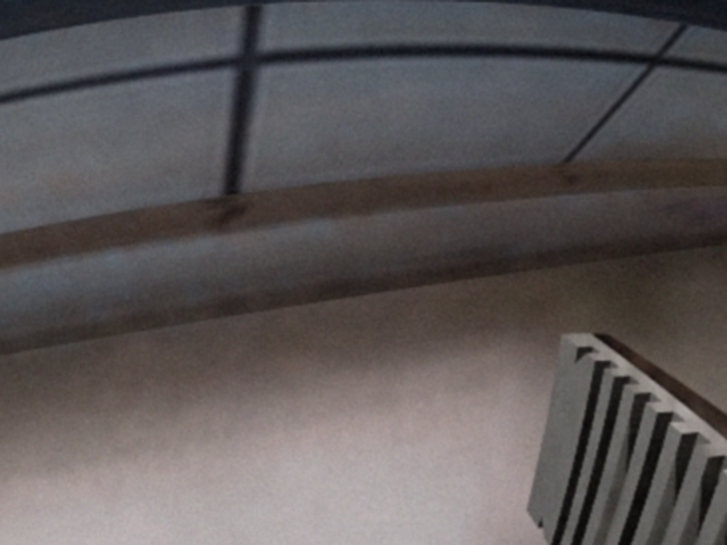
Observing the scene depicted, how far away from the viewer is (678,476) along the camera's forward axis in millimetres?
50

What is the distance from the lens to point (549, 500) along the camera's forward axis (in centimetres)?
7.2

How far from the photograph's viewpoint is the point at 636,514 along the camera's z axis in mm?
56

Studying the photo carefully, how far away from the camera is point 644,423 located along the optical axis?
2.17 inches
